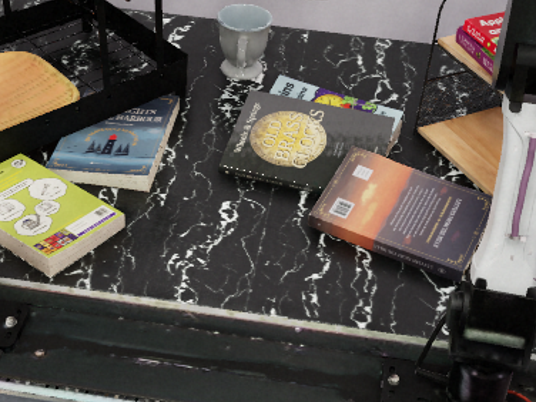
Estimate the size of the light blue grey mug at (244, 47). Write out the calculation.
Real span: about 12.1 cm
Opposite edges: (244, 4), (244, 79)
Apparent span = 79 - 4 = 75 px
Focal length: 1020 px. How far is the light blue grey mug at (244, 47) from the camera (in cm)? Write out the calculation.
Depth = focal length * real span / apparent span = 1020 * 12.1 / 75 = 164.6 cm
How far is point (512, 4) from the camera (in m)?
0.941
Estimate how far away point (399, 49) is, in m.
1.724
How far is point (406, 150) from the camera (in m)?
1.490
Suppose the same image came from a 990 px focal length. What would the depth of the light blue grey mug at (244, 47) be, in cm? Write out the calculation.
Depth = focal length * real span / apparent span = 990 * 12.1 / 75 = 159.7 cm
